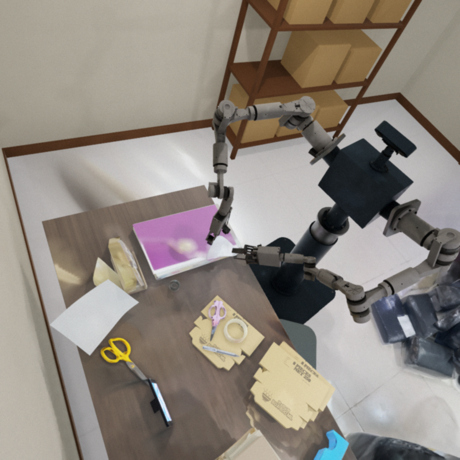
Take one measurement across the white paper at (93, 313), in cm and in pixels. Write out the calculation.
True span ≈ 16.2 cm
Edge pixels: (78, 299), (111, 329)
Apparent span = √((111 − 78)² + (329 − 299)²) = 45 px
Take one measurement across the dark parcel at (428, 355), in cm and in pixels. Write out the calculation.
True span ≈ 22.7 cm
Edge pixels: (423, 375), (432, 341)
Apparent span = √((432 − 423)² + (375 − 341)²) = 35 px
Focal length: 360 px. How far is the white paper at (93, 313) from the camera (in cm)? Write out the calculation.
Distance from the camera = focal length × true span ÷ apparent span = 360 × 16.2 ÷ 45 = 129.6 cm
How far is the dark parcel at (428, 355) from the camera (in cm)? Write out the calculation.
Distance from the camera = focal length × true span ÷ apparent span = 360 × 22.7 ÷ 35 = 233.5 cm
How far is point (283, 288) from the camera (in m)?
2.18
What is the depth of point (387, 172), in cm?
141.4
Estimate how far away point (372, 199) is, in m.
1.41
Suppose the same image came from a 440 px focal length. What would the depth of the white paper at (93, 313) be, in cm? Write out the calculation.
Distance from the camera = focal length × true span ÷ apparent span = 440 × 16.2 ÷ 45 = 158.4 cm
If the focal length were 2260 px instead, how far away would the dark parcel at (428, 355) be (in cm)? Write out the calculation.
Distance from the camera = focal length × true span ÷ apparent span = 2260 × 22.7 ÷ 35 = 1465.8 cm
